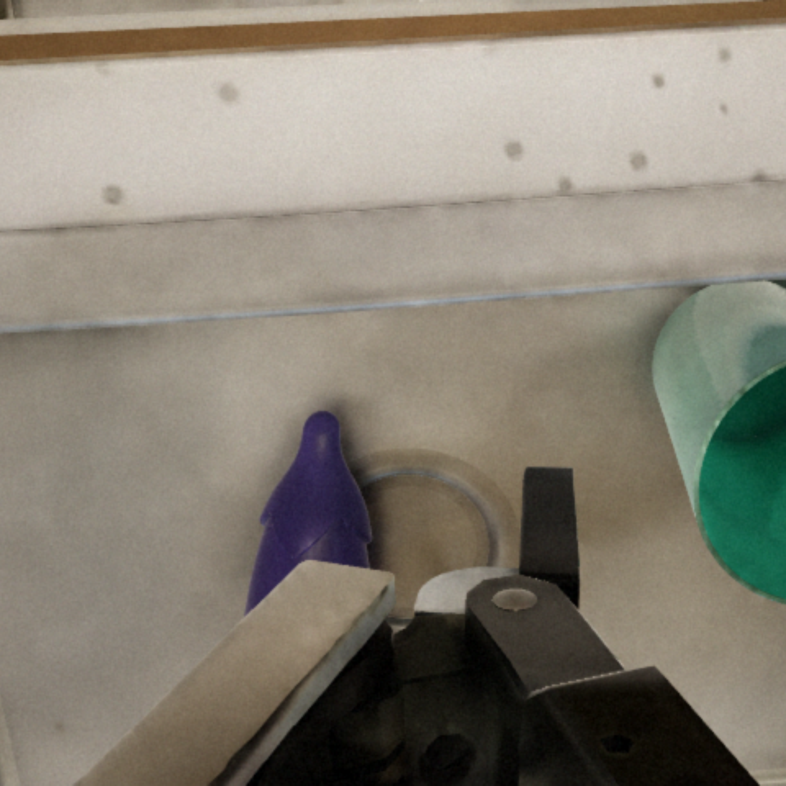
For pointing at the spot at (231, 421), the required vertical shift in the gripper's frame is down.
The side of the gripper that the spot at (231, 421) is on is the left.
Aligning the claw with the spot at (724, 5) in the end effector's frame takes 0.2 cm to the left and 6.8 cm up.
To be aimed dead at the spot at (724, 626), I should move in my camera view down.
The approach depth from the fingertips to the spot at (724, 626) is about 9.5 cm.
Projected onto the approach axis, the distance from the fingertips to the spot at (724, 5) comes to 3.6 cm.
